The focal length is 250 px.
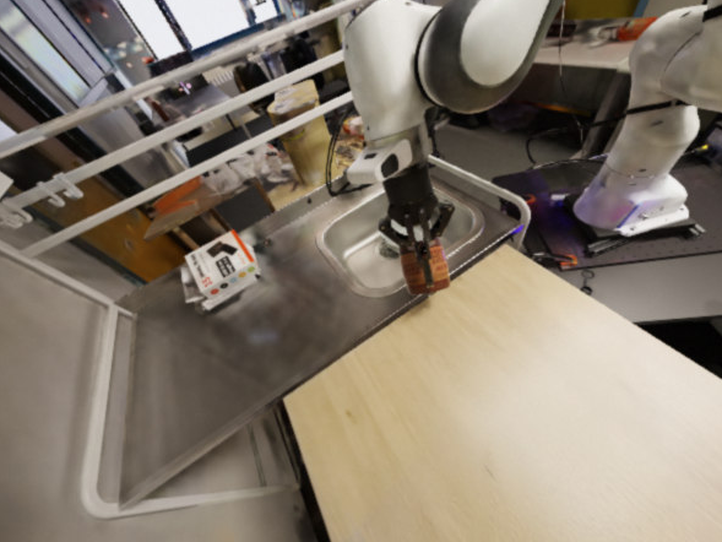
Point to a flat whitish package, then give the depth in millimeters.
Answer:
(190, 288), 769 millimeters

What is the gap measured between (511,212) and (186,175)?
96.7cm

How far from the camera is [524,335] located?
50.9 cm

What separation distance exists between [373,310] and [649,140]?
2.155 ft

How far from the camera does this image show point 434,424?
45.7 centimetres

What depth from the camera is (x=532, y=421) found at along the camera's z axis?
427 mm

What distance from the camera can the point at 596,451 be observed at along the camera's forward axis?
38.8cm

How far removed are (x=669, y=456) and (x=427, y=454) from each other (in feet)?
1.123

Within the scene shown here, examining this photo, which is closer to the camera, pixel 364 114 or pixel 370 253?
pixel 364 114

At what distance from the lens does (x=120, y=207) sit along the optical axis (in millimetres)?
652

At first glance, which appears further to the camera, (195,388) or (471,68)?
(195,388)

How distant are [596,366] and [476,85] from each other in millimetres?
512

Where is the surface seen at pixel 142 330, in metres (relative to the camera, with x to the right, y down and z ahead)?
(-0.659, 0.179, 0.780)

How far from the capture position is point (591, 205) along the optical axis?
63.9 cm

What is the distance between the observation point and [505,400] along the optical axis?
0.453 metres

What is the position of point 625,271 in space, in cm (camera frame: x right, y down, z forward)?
(65.3, 0.0, 61.8)

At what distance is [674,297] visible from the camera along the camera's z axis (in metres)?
0.560
